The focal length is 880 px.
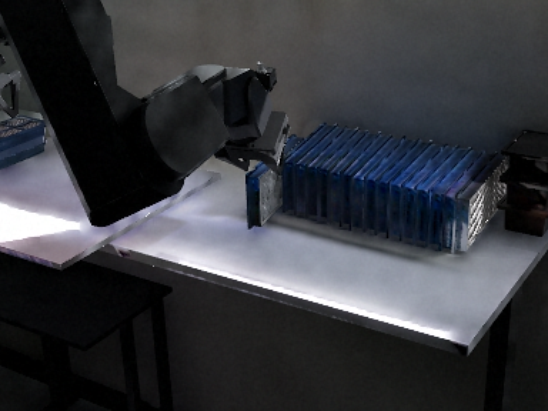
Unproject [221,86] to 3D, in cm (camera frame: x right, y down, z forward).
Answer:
(-6.2, -14.2, 105.2)

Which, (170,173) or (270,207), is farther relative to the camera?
(270,207)

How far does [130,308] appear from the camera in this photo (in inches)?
68.41

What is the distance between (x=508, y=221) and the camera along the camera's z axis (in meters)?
1.257

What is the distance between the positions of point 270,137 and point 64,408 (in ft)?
3.848

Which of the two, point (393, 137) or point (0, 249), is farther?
point (393, 137)

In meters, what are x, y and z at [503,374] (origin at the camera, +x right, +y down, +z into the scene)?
(0.360, 0.266, 1.380)

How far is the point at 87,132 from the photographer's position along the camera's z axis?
819 mm

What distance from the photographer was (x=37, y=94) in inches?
32.81

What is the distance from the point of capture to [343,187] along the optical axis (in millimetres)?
1267

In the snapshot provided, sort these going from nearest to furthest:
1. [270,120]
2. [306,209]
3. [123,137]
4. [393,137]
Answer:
[123,137], [270,120], [306,209], [393,137]

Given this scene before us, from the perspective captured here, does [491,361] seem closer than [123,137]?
No

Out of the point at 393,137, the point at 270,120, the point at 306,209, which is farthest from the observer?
the point at 393,137

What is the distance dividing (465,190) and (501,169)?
13.2cm

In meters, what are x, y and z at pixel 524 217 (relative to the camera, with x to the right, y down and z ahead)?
(0.354, 0.017, 1.241)

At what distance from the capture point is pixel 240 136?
117.3cm

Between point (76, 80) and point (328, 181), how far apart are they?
0.531 metres

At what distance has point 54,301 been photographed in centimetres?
177.3

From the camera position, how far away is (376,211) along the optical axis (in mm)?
1245

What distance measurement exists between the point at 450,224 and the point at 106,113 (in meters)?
0.558

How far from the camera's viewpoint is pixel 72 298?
1781 millimetres

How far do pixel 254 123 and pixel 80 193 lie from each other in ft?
1.172

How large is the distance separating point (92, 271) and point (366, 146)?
0.787 m
